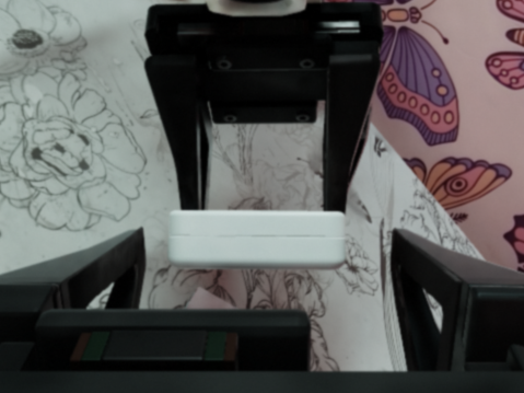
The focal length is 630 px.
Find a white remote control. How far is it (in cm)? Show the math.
Position in the image: (230, 233)
Edges: (168, 239), (345, 241)
Apparent span = √((345 − 168)² + (241 − 239)²) = 177 px
Physical span ≈ 5.0 cm
Depth = focal length × physical span / apparent span = 630 × 5.0 / 177 = 17.8 cm
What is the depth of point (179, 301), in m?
0.36
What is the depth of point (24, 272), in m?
0.14
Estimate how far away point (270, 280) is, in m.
0.42
